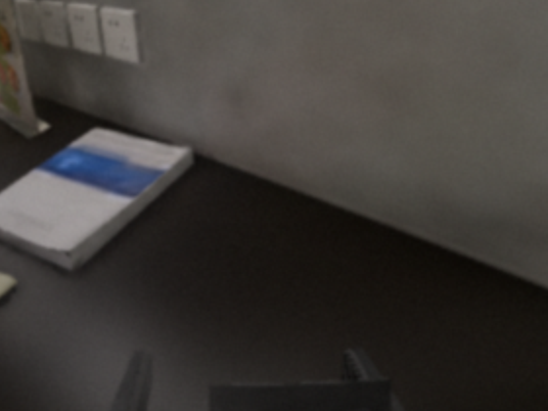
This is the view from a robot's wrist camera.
> Is the white book at (96, 184) nearer the camera than pixel (278, 400), or is it the reverse?
pixel (278, 400)
> depth from camera for pixel (355, 357)
Give it in inches.
7.3 in
> How far from the camera would you say pixel (36, 188) is in inches?
29.3 in
> How far off is pixel (94, 241) from whoever took this picture in inches?
25.9 in
> Checking: how far is pixel (104, 141) from my camera right now in inches?
34.0 in
> Find the depth of pixel (85, 147). Give it in inches.
33.4 in
> Guess how far pixel (294, 394) is from the lens. Give it in inches.
2.9 in
> Measure pixel (85, 147) to the white book at (96, 184), straight line. Give it in inches.
5.0 in
